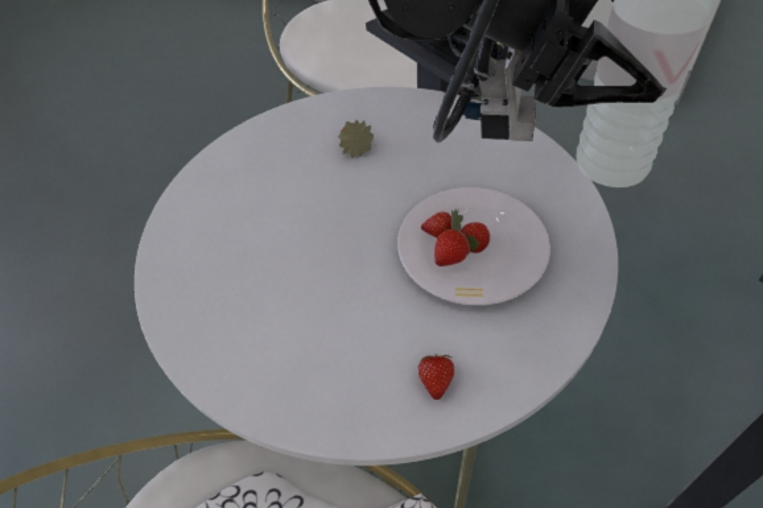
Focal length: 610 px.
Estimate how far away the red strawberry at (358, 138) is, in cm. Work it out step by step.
Actual size: about 4.1 cm
Opposite edges: (340, 141), (373, 136)
Size in pixels = sqrt((373 - 340)^2 + (141 - 136)^2) = 33 px
Distance = focal length * actual size / size in pixels = 610 * 4.1 / 33 = 75.8 cm
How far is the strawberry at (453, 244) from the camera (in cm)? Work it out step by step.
Actual size: about 3.8 cm
Opposite edges: (443, 266), (460, 232)
Size in pixels = sqrt((460 - 443)^2 + (266 - 232)^2) = 38 px
Distance = focal length * actual size / size in pixels = 610 * 3.8 / 38 = 61.0 cm
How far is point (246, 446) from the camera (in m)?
0.716
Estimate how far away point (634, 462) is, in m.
1.195
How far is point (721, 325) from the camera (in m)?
1.393
